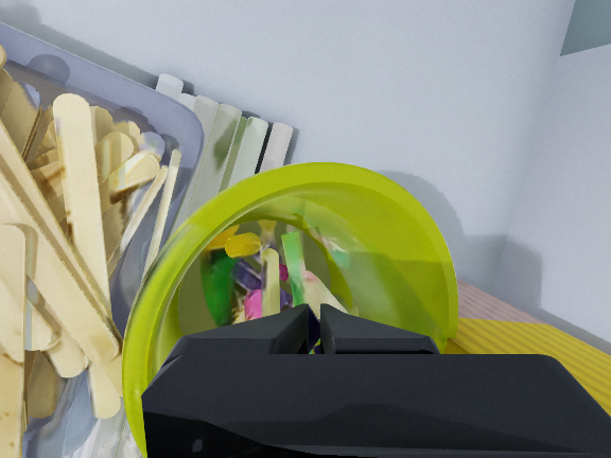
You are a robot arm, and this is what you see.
the craft stick at pixel (83, 213) camera distance	13 cm
estimated depth of the glue stick at pixel (216, 143)	20 cm
depth at the spot at pixel (47, 5)	18 cm
camera range to the popsicle stick at pixel (11, 348)	13 cm
the spot at pixel (248, 16) camera depth	22 cm
the craft stick at pixel (83, 213) / the glue stick at pixel (216, 143) distance	8 cm
